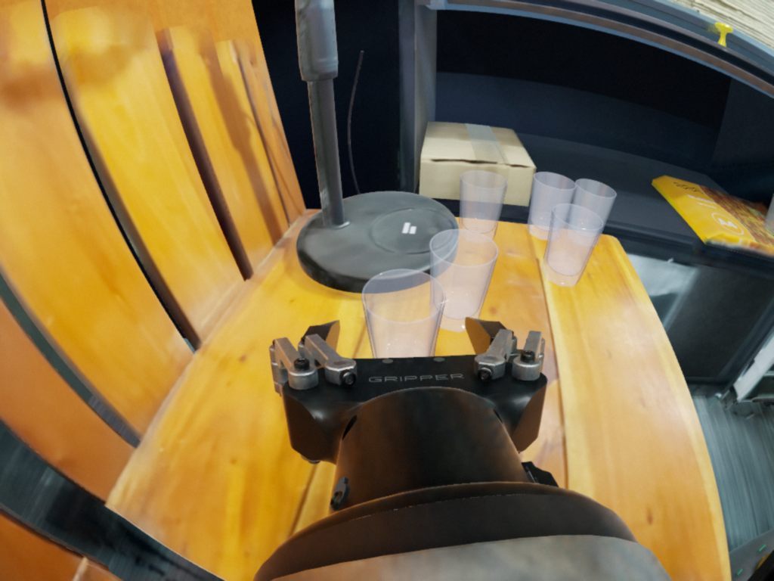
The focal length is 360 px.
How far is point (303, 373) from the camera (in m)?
0.114
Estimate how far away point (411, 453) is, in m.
0.065
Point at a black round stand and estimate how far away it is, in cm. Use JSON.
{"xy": [366, 243], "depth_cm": 34.7}
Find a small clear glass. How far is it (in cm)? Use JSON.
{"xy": [391, 311], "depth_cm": 25.5}
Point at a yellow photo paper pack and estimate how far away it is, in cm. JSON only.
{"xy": [729, 228], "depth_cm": 40.1}
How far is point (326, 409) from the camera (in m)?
0.106
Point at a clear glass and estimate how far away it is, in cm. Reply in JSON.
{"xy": [475, 190], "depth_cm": 34.6}
